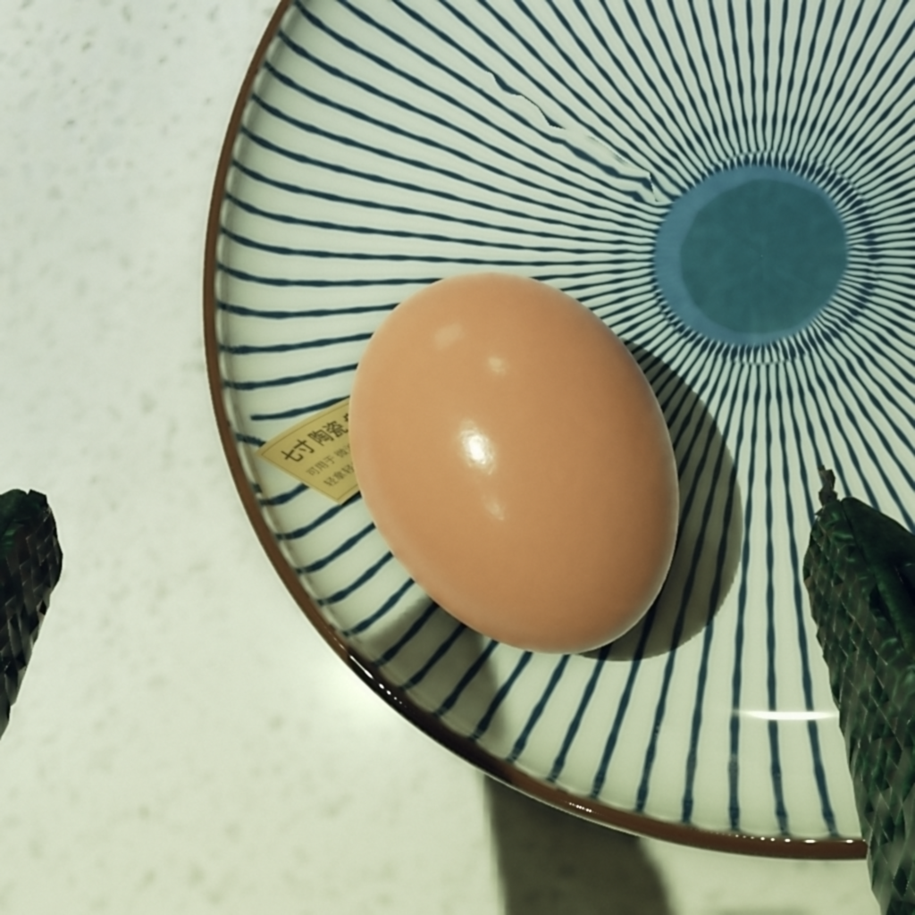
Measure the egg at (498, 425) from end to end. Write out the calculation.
Actual span ≈ 5.3 cm
Edge pixels: (428, 285), (607, 644)
Apparent span = √((607 − 428)² + (644 − 285)²) = 401 px
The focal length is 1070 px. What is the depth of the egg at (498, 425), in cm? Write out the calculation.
Distance from the camera = focal length × actual span ÷ apparent span = 1070 × 5.3 ÷ 401 = 14.1 cm
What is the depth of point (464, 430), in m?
0.132
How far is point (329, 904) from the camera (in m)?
0.182
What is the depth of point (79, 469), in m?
0.210
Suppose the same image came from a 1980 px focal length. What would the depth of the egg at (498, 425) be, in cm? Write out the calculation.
Distance from the camera = focal length × actual span ÷ apparent span = 1980 × 5.3 ÷ 401 = 26.2 cm
